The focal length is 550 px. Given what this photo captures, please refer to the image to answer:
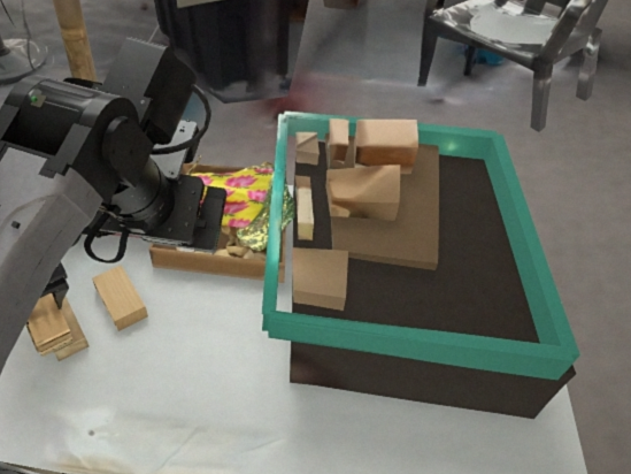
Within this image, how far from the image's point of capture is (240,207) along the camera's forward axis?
0.960 metres

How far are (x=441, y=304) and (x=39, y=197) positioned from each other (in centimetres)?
57.7

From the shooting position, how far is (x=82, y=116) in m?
0.328

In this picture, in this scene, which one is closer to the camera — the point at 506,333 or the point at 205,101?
the point at 205,101

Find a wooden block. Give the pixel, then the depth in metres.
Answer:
(131, 306), 0.849 metres

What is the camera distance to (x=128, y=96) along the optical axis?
0.400m

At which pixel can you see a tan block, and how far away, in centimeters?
(369, 200), 79.9 centimeters

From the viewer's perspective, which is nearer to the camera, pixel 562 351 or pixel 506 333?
pixel 562 351

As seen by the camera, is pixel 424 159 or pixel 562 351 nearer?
pixel 562 351

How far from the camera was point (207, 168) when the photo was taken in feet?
3.449

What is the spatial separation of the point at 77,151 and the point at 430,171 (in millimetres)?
673

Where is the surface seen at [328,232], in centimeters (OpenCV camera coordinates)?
(1.8, -0.7, 83.9)

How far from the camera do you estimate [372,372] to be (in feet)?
2.537

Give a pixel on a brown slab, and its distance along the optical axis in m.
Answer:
(418, 232), 0.816 m

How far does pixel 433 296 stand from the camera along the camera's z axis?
776mm

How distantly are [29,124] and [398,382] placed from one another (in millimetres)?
606

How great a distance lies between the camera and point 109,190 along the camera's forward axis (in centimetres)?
36.6

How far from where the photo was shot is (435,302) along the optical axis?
77.0 centimetres

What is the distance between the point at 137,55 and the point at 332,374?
533 mm

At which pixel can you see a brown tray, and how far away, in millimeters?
(254,267), 914 millimeters

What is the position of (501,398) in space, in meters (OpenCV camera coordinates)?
(0.255, 0.222, 0.788)
